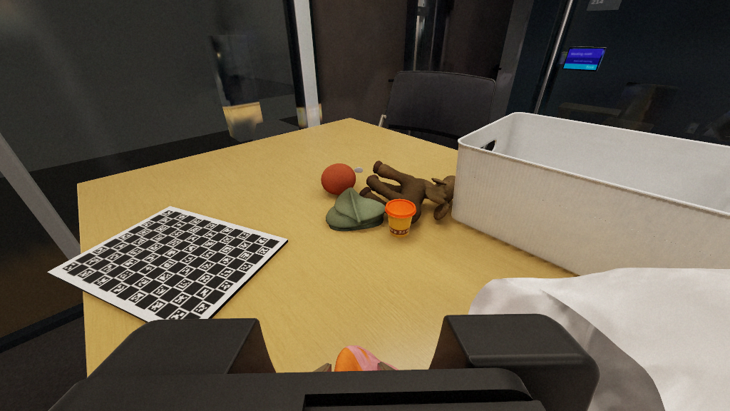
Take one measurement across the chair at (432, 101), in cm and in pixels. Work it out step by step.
Actual size ~ 47.9 cm
Edge pixels: (390, 94), (491, 111)
Size in pixels = sqrt((491 - 390)**2 + (111 - 94)**2) = 102 px
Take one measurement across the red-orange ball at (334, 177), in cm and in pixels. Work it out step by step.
Actual size ~ 7.9 cm
Edge pixels: (321, 175), (355, 182)
Size in pixels = sqrt((355 - 321)**2 + (182 - 175)**2) = 35 px
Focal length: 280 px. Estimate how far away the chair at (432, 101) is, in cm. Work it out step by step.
Distance from the camera = focal length * actual size / size in pixels = 280 * 47.9 / 102 = 131.5 cm
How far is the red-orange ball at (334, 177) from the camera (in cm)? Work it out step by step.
Distance from the camera = focal length * actual size / size in pixels = 280 * 7.9 / 35 = 63.2 cm
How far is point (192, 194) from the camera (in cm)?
67.4
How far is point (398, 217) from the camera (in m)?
0.49
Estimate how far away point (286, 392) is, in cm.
3.4
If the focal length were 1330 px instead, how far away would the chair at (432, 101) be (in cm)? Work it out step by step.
Distance from the camera = focal length * actual size / size in pixels = 1330 * 47.9 / 102 = 624.6 cm
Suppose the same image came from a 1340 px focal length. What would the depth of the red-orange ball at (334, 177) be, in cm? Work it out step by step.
Distance from the camera = focal length * actual size / size in pixels = 1340 * 7.9 / 35 = 302.5 cm
